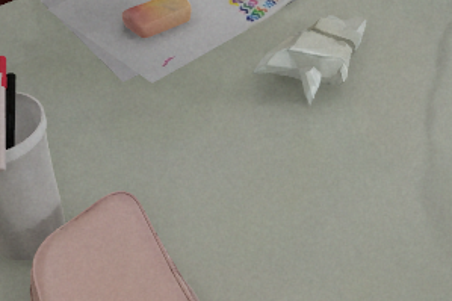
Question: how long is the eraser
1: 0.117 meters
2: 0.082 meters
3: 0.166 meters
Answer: 2: 0.082 meters

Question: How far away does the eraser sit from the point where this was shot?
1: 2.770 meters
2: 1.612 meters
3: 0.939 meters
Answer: 3: 0.939 meters

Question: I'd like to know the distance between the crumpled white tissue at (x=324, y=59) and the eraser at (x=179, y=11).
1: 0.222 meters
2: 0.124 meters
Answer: 1: 0.222 meters

